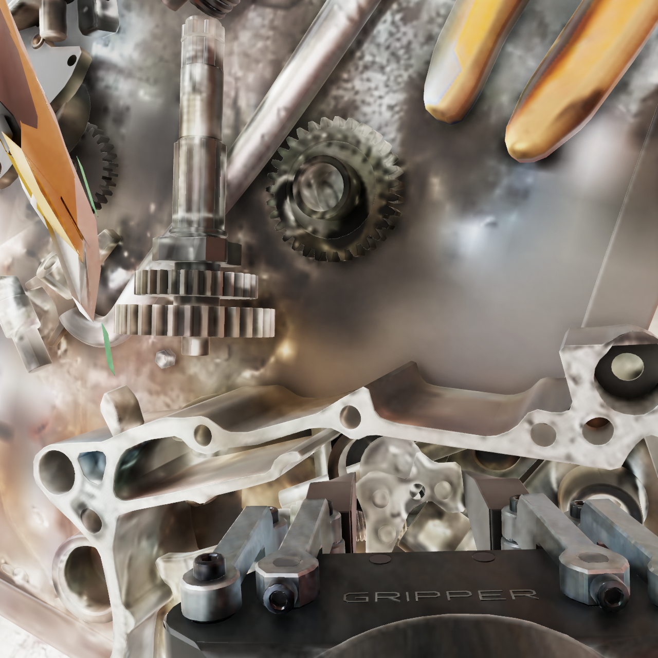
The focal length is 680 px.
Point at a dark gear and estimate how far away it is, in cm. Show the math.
Position in the image: (298, 177)
Edge pixels: (335, 116), (335, 262)
Size in the image = 262 - 116 = 146 px
Real size ≈ 5.6 cm
Depth = focal length · real size / size in the image = 680 · 5.6 / 146 = 26.1 cm
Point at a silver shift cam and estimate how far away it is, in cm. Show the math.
Position in the image: (381, 500)
Edge pixels: (357, 499), (462, 480)
Size in the image = √((462 - 357)² + (499 - 480)²) = 107 px
Real size ≈ 3.4 cm
Depth = focal length · real size / size in the image = 680 · 3.4 / 107 = 21.6 cm
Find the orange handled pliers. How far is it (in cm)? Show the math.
Position in the image: (584, 45)
Edge pixels: (547, 53), (608, 94)
Size in the image = √((608 - 547)² + (94 - 53)²) = 73 px
Real size ≈ 2.4 cm
Depth = focal length · real size / size in the image = 680 · 2.4 / 73 = 22.4 cm
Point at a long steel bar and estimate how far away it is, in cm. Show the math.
Position in the image: (276, 105)
Edge pixels: (271, 85), (305, 109)
Size in the image = √((305 - 271)² + (109 - 85)²) = 42 px
Real size ≈ 1.6 cm
Depth = focal length · real size / size in the image = 680 · 1.6 / 42 = 25.9 cm
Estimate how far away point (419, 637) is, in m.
0.081
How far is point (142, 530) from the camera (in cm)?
27.0
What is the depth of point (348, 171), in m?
0.251
